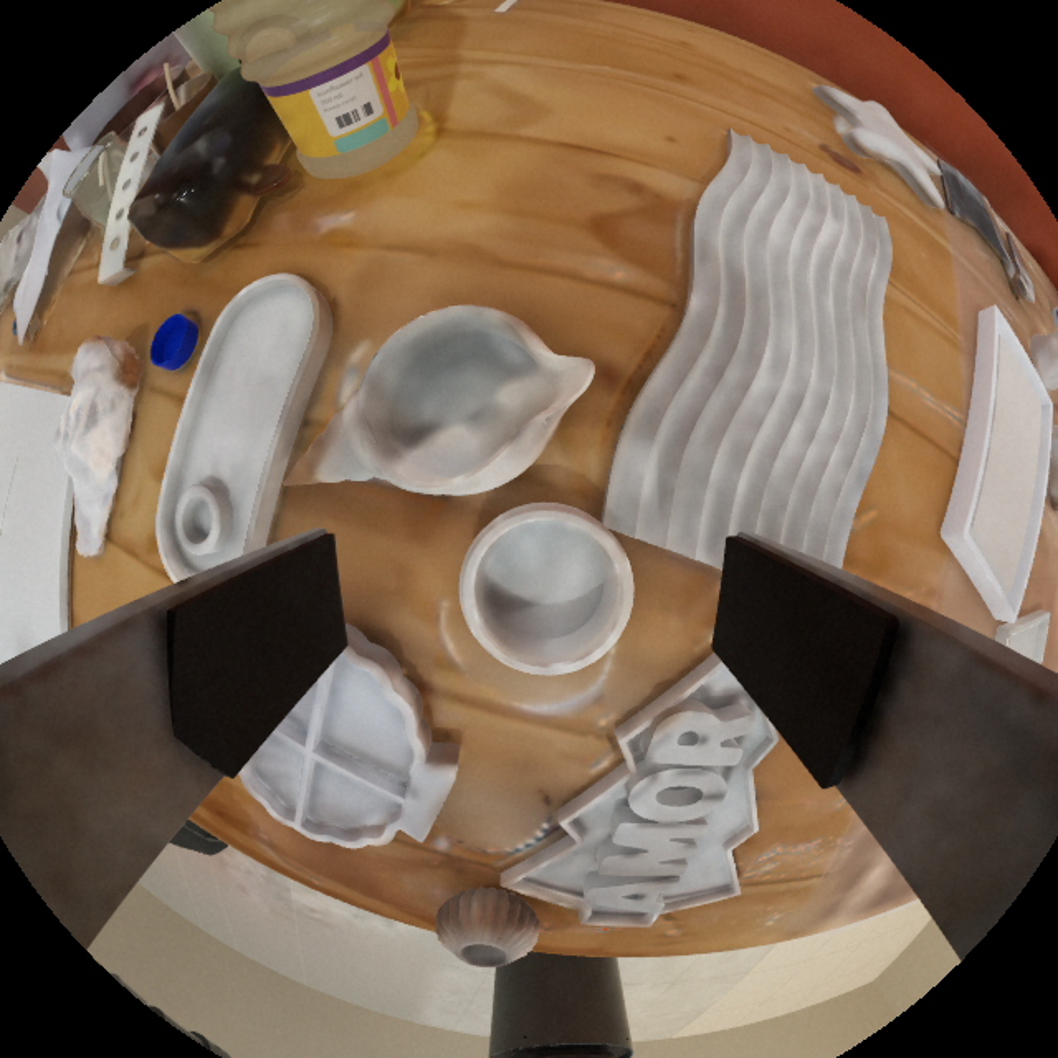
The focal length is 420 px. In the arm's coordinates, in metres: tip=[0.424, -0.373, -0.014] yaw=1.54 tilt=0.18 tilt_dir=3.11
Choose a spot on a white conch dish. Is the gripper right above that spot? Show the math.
White conch dish: at (463, 424)
Going straight down, the gripper lands at: (532, 566)
Gap right in the image ≈ -0.026 m
Gap up in the image ≈ 0.053 m
Image right, in the arm's axes = (cos(yaw), sin(yaw)) = (cos(1.54), sin(1.54)) = (0.031, 1.000)
Image up, in the arm's axes = (-sin(yaw), cos(yaw)) = (-1.000, 0.031)
Move = gap right * image right + gap up * image up = -0.026 * (0.031, 1.000) + 0.053 * (-1.000, 0.031) = (-0.054, -0.024) m
Goal = tip + move = (0.424, -0.373) + (-0.054, -0.024) = (0.370, -0.397) m
Length of the move = sqrt((-0.054)^2 + (-0.024)^2) = 0.059 m
Lined up (within 0.02 m)? 0.059 >= 0.02, so no
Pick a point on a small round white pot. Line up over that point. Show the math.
Small round white pot: at (524, 617)
Going straight down, the gripper lands at: (532, 566)
Gap right in the image ≈ -0.002 m
Gap up in the image ≈ -0.019 m
Image right, in the arm's axes = (cos(yaw), sin(yaw)) = (cos(1.54), sin(1.54)) = (0.031, 1.000)
Image up, in the arm's axes = (-sin(yaw), cos(yaw)) = (-1.000, 0.031)
Move = gap right * image right + gap up * image up = -0.002 * (0.031, 1.000) + (-0.019) * (-1.000, 0.031) = (0.019, -0.003) m
Goal = tip + move = (0.424, -0.373) + (0.019, -0.003) = (0.443, -0.376) m
Length of the move = sqrt(0.019^2 + (-0.003)^2) = 0.019 m
Already lined up (within 0.02 m)? 0.019 < 0.02, so yes
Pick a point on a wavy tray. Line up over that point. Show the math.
Wavy tray: at (764, 278)
Going straight down, the gripper lands at: (532, 566)
Gap right in the image ≈ 0.107 m
Gap up in the image ≈ 0.130 m
Image right, in the arm's axes = (cos(yaw), sin(yaw)) = (cos(1.54), sin(1.54)) = (0.031, 1.000)
Image up, in the arm's axes = (-sin(yaw), cos(yaw)) = (-1.000, 0.031)
Move = gap right * image right + gap up * image up = 0.107 * (0.031, 1.000) + 0.130 * (-1.000, 0.031) = (-0.127, 0.111) m
Goal = tip + move = (0.424, -0.373) + (-0.127, 0.111) = (0.297, -0.262) m
Length of the move = sqrt((-0.127)^2 + 0.111^2) = 0.169 m
Already lined up (within 0.02 m)? 0.169 >= 0.02, so no
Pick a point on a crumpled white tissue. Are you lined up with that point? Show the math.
Crumpled white tissue: at (81, 452)
Going straight down, the gripper lands at: (532, 566)
Gap right in the image ≈ -0.253 m
Gap up in the image ≈ 0.056 m
Image right, in the arm's axes = (cos(yaw), sin(yaw)) = (cos(1.54), sin(1.54)) = (0.031, 1.000)
Image up, in the arm's axes = (-sin(yaw), cos(yaw)) = (-1.000, 0.031)
Move = gap right * image right + gap up * image up = -0.253 * (0.031, 1.000) + 0.056 * (-1.000, 0.031) = (-0.064, -0.251) m
Goal = tip + move = (0.424, -0.373) + (-0.064, -0.251) = (0.360, -0.624) m
Length of the move = sqrt((-0.064)^2 + (-0.251)^2) = 0.259 m
Lined up (within 0.02 m)? 0.259 >= 0.02, so no
